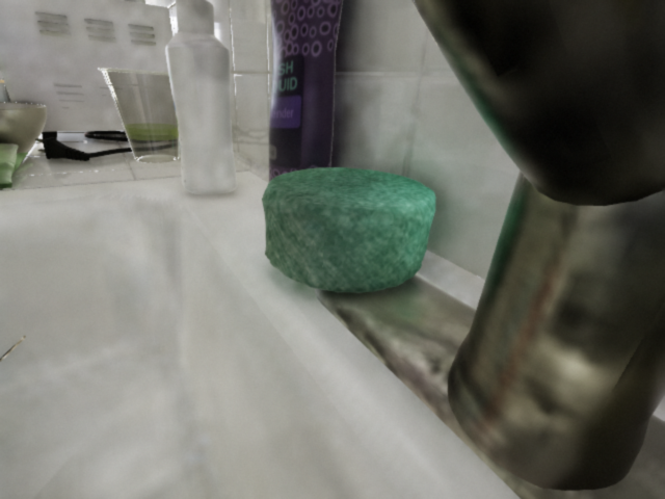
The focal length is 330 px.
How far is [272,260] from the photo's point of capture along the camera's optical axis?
0.190 metres

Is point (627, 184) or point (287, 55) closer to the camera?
point (627, 184)

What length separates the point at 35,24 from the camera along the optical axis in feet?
1.473

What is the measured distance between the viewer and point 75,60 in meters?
0.482

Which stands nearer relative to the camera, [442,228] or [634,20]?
[634,20]

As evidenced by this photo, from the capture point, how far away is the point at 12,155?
37.9 cm

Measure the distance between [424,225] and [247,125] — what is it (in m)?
0.344

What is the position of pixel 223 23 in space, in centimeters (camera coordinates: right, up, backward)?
(-14.2, 29.6, -43.6)

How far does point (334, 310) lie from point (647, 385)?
0.118 metres

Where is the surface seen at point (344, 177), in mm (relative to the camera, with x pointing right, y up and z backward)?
(8, 45, -209)

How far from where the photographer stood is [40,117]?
0.425 meters

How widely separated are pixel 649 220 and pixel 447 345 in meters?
0.091

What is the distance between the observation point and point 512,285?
88 mm

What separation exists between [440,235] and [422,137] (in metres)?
0.061

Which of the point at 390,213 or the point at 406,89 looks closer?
the point at 390,213

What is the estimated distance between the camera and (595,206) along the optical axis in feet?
0.223

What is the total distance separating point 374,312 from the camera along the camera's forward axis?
160 mm

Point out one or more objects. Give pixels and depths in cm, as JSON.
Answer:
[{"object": "green sponge", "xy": [321, 216], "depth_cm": 15.5}, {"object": "black power cord", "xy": [59, 152], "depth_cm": 42.7}, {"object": "soap dispenser bottle", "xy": [209, 168], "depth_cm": 32.7}]
